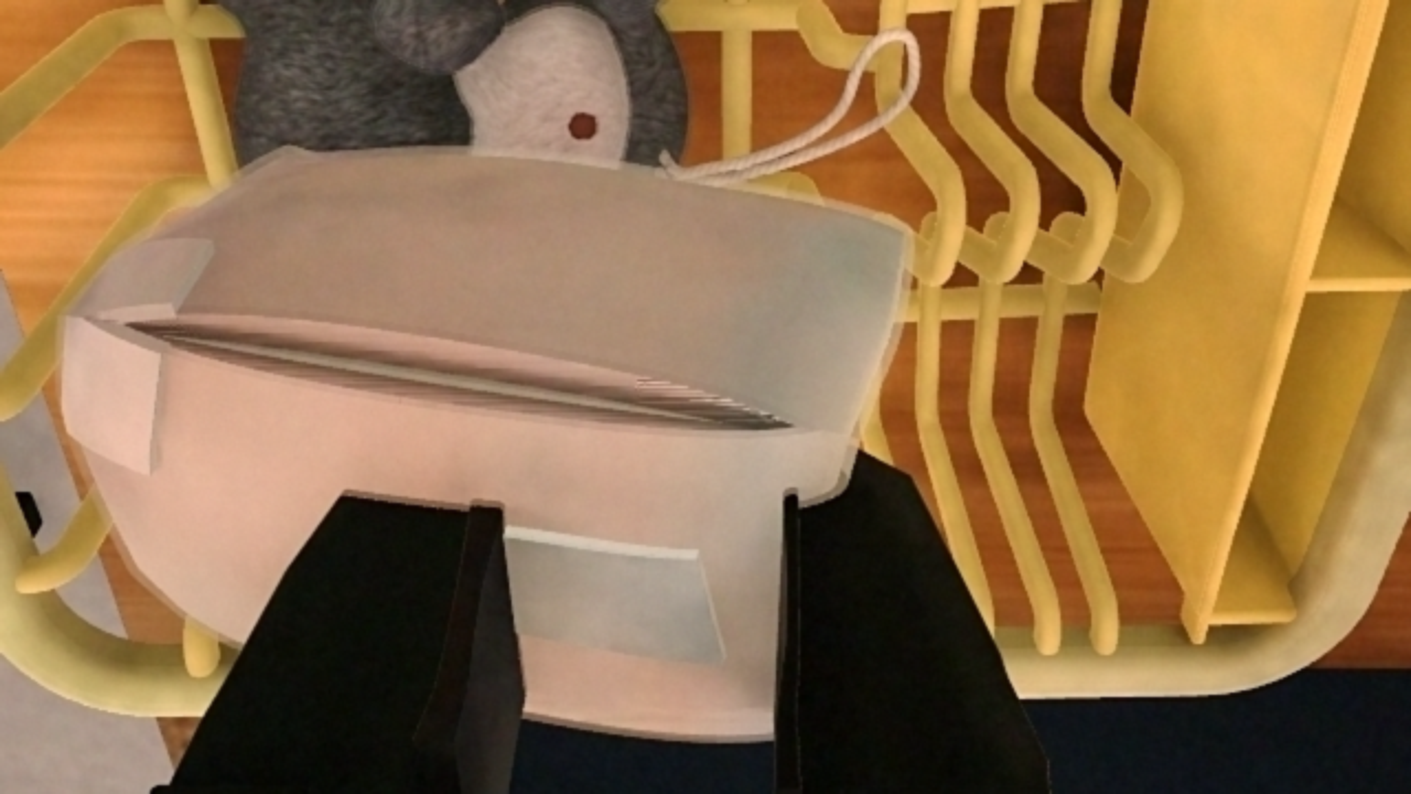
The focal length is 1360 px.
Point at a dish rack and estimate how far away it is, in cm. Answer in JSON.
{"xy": [1202, 373], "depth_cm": 17.5}
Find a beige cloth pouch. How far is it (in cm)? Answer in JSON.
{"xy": [671, 459], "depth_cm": 10.7}
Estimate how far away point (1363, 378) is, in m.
0.169
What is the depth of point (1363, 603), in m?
0.181
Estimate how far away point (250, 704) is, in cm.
9.3
